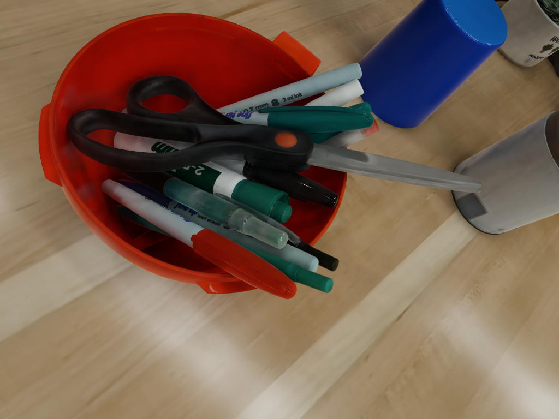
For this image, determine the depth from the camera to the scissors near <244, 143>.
Looks like 18.1 centimeters.

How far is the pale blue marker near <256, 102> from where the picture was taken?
The depth is 21.3 centimeters.

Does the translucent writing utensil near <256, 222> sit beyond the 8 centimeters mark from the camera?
Yes.

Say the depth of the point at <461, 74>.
That's 28.8 centimeters.

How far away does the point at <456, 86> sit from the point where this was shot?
It's roughly 30.3 centimeters from the lens.

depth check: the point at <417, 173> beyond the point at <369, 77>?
No.

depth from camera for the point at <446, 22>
It's 26.2 centimeters away.

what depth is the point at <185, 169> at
I'd say 20.0 centimeters.

